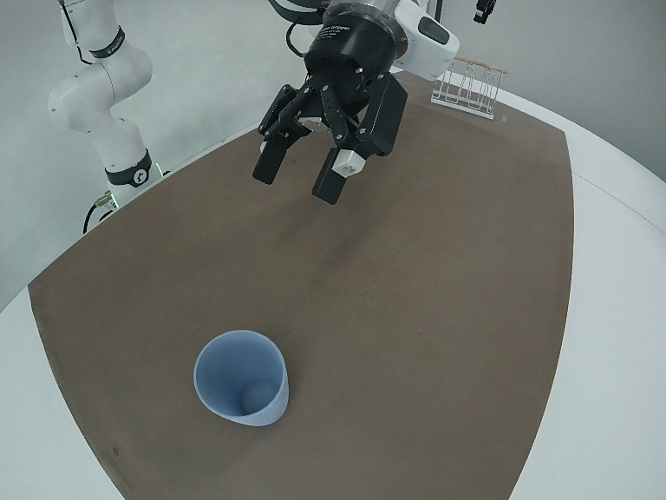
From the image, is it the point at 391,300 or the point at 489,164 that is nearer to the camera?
the point at 391,300

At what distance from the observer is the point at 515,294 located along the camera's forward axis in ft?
1.334

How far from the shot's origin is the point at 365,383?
322 millimetres

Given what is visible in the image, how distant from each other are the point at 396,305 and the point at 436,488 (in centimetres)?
23.9

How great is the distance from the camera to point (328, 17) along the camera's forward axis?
0.227 m

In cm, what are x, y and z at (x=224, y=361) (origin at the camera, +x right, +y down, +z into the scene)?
(-10.4, 10.7, 26.2)

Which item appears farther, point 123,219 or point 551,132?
point 551,132

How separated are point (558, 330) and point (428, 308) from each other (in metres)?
0.218

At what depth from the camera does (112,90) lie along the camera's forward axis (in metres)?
0.421

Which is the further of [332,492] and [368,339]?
[368,339]

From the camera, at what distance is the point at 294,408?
0.299m

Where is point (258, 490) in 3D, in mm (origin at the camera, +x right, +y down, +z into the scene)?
(-76, 247, 234)

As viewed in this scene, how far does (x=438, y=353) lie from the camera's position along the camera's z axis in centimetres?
34.7

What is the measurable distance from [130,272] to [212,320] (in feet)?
0.604

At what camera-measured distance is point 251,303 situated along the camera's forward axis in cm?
38.9

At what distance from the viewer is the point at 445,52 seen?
21.4cm

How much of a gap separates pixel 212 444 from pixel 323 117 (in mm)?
342

